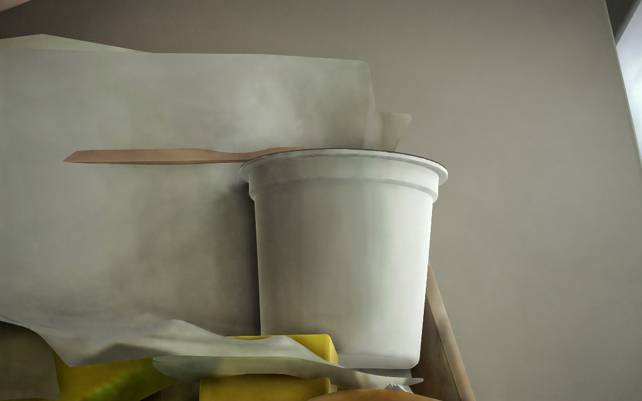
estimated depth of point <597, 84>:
77.0 cm.
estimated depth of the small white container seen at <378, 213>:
59.6 cm.
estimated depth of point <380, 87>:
74.5 cm.
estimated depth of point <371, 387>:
58.1 cm.
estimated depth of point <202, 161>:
62.6 cm.
